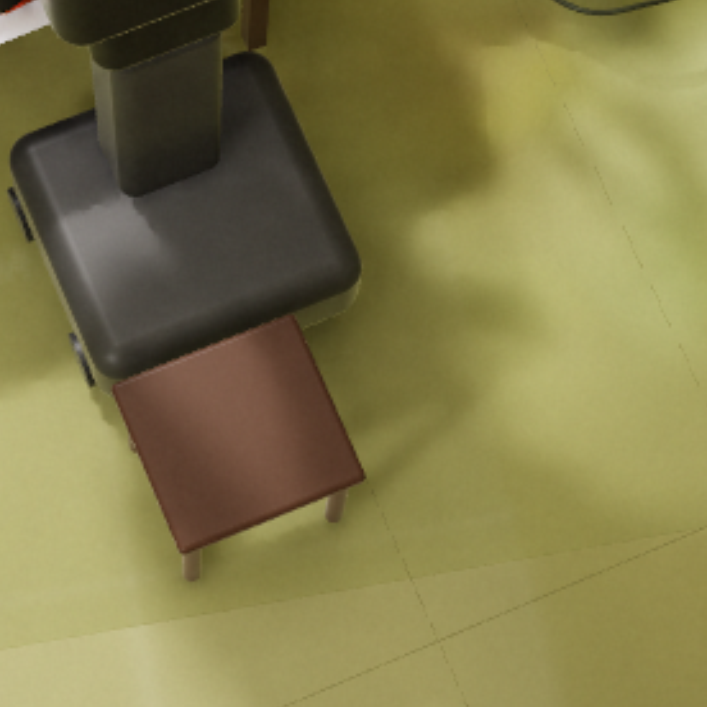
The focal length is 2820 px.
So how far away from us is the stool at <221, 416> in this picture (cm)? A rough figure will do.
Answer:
450 centimeters
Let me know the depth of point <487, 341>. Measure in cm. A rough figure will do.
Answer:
490 centimeters
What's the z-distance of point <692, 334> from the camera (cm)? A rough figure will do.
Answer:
493 centimeters
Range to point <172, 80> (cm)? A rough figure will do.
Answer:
424 centimeters
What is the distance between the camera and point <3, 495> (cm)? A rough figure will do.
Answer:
479 centimeters
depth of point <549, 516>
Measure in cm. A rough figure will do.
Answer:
482 centimeters
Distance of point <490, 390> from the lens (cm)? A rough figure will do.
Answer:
488 centimeters
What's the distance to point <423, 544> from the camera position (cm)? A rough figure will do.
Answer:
480 centimeters
